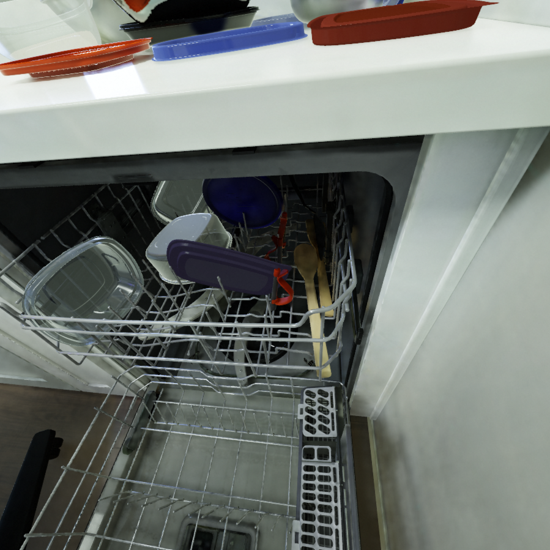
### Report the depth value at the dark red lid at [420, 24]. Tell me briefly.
Maybe 19.8 cm.

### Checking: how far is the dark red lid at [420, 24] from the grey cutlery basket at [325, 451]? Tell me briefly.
About 65.0 cm.

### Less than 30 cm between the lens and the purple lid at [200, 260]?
No.

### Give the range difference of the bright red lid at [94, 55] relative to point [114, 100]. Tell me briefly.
It's 10.1 cm deeper.

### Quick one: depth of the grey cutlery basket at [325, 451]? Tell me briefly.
Estimated at 53.7 cm.

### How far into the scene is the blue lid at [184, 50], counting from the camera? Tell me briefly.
Its depth is about 26.0 cm.

